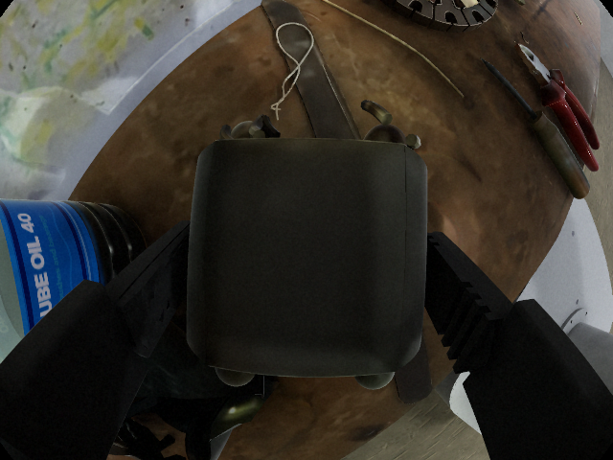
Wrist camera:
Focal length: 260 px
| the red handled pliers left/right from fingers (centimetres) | right: 24 |
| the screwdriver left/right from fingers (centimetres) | right: 23 |
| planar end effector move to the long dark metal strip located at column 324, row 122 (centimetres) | right: 1 / up: 3 |
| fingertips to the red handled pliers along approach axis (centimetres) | 12 |
